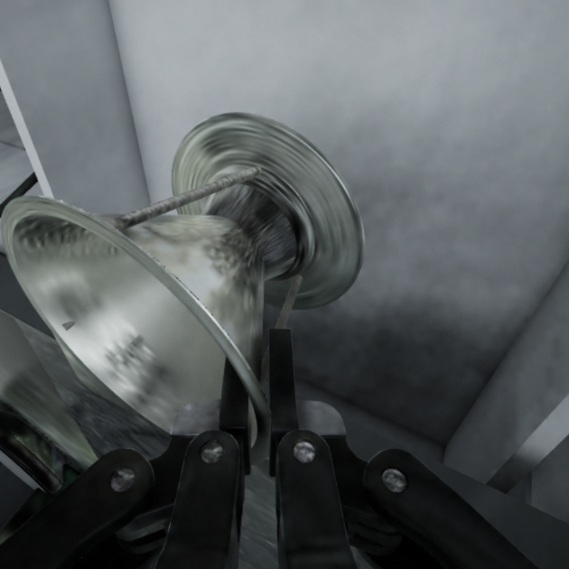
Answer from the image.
The coffee dripper located at column 163, row 315 or the point at column 140, row 150: which one is farther away from the camera? Answer: The point at column 140, row 150
Give the depth of the point at column 319, row 214 relative to the camera. Report lengths in inches. Answer: Approximately 6.0 inches
Depth estimate for the point at column 221, row 115, please. Report lengths in inches. Answer: Approximately 5.8 inches
Taking the point at column 308, row 28 as the reference, how far behind it is the point at column 354, row 398 in depth in inches? Answer: Approximately 8.3 inches
Determine the additional camera distance of the point at column 421, row 69 over the point at column 135, row 300. Report lengths in inches. Answer: Approximately 2.0 inches
Quick check: how far is the coffee dripper located at column 163, row 315 from the point at column 308, row 28 in inches? Answer: Approximately 7.4 inches
what is distance between the point at column 421, row 69 and the point at column 135, row 300
Report lengths in inches. Answer: Approximately 7.7 inches
